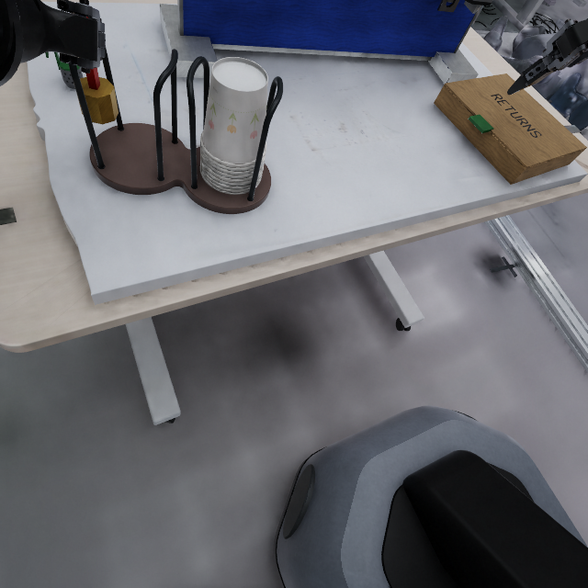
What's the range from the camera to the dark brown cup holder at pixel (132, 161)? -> About 45.3 cm.
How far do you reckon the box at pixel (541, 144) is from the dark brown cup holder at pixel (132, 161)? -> About 59.7 cm.
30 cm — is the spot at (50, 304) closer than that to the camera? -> No.
